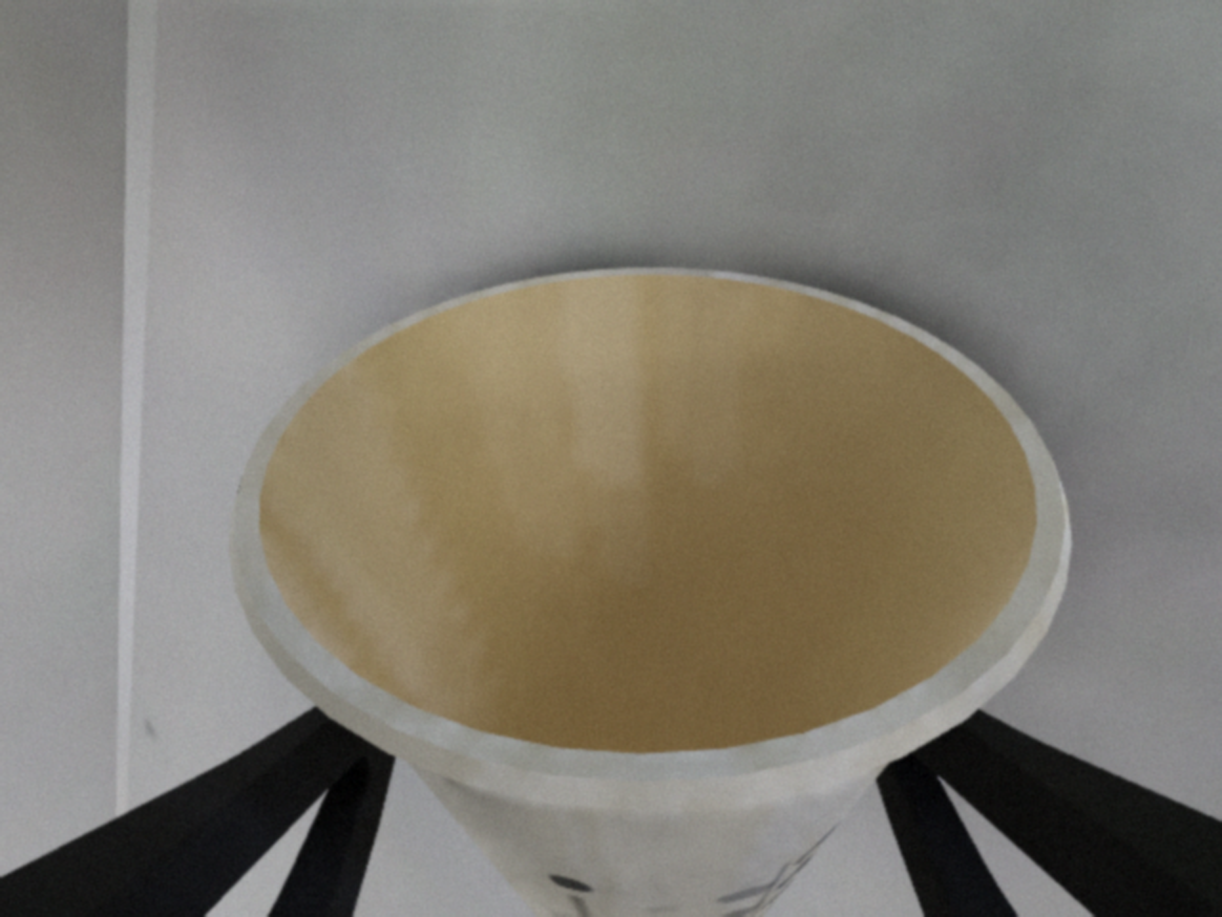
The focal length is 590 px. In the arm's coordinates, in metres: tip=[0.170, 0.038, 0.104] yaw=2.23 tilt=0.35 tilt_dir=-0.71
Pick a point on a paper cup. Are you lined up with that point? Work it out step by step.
Paper cup: pixel (793, 587)
Going straight down, the gripper lands at: (667, 593)
Gap right in the picture ≈ 0.027 m
Gap up in the picture ≈ 0.014 m
Picture right, in the arm's axes = (cos(yaw), sin(yaw)) = (cos(2.23), sin(2.23)) = (-0.612, 0.790)
Picture up, in the arm's axes = (-sin(yaw), cos(yaw)) = (-0.790, -0.612)
Move = gap right · picture right + gap up · picture up = 0.027 · (-0.612, 0.790) + 0.014 · (-0.790, -0.612) = (-0.028, 0.013) m
New position = tip + move = (0.170, 0.038) + (-0.028, 0.013) = (0.142, 0.051) m
Length of the move = √((-0.028)² + 0.013²) = 0.031 m
Lined up (within 0.02 m)? 0.031 ≥ 0.02, so no
